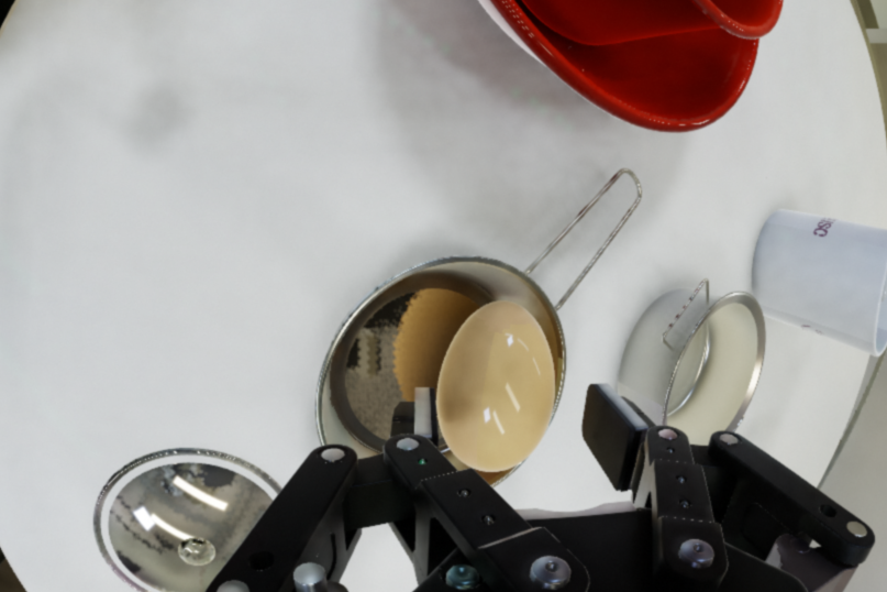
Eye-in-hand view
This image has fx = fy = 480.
(1) Which way, up or down in the wrist camera picture, should the jaws move so they point straight at the surface at <634, 41>?
A. up B. down
Solution: A
(2) what's the in-plane offset to the white mug @ <853, 307> from the tool tip's line
A. 0.223 m right, then 0.031 m up B. 0.223 m right, then 0.031 m down C. 0.223 m left, then 0.031 m up D. 0.223 m left, then 0.031 m down
Solution: A
(3) Along the line the hand is pointing, how far ahead of the fingertips does the white mug @ <853, 307> lie?
A. 0.041 m B. 0.015 m C. 0.025 m
Solution: A
(4) Estimate the sideways and vertical offset of the surface at <501, 74> from the gripper's line of sight.
A. 0.000 m right, then 0.121 m up B. 0.000 m right, then 0.121 m down
Solution: A
(5) The surface at <634, 41>: how far in front of the fingers, along the direction the hand points?
A. 0.055 m B. 0.105 m C. 0.029 m
Solution: A
(6) How far sideways, vertically and forward or back is the surface at <340, 39> from the tool tip?
A. 0.060 m right, then 0.128 m up, then 0.015 m forward B. 0.060 m right, then 0.128 m down, then 0.015 m forward C. 0.060 m left, then 0.128 m up, then 0.015 m forward D. 0.060 m left, then 0.128 m down, then 0.015 m forward
Solution: C
(7) Am I to the right of the surface at <634, 41>, meaning I should slide left?
A. Yes B. No
Solution: B
